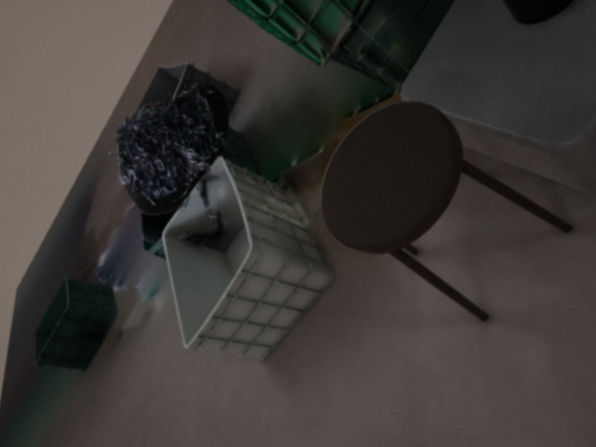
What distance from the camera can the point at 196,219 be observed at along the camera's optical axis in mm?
1761

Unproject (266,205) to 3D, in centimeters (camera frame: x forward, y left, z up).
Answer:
(147.3, 10.9, 6.2)

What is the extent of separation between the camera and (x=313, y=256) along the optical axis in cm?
140.7

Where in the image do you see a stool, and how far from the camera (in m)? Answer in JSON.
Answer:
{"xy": [392, 150], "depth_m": 0.787}

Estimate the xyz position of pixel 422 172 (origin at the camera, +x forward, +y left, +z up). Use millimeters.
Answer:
(720, -207, 84)

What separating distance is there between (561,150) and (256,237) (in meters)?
0.782

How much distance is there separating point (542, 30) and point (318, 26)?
57.2cm

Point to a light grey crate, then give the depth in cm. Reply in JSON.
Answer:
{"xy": [256, 245], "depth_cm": 122.7}

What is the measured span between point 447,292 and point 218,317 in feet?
2.239

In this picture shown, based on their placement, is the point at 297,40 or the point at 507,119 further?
the point at 297,40

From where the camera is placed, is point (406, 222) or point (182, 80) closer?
point (406, 222)

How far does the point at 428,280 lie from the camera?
33.39 inches

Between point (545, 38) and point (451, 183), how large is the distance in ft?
1.315

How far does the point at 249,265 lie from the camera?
1216 millimetres

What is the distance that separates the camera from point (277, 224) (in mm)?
1422

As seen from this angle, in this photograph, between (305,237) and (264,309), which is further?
(305,237)

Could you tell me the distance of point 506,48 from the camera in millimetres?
890

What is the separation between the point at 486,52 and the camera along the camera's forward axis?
3.028 feet

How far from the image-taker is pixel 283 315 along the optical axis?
1398mm
